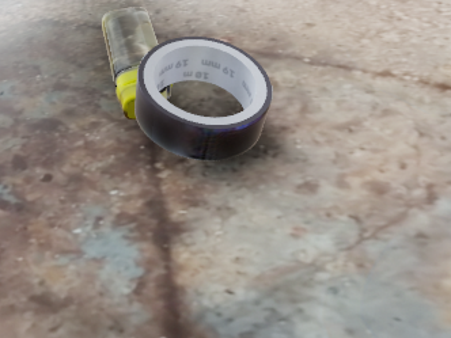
**Question:** Do you know how wide the tape roll is?
**Answer:** It measures about 5.2 centimeters.

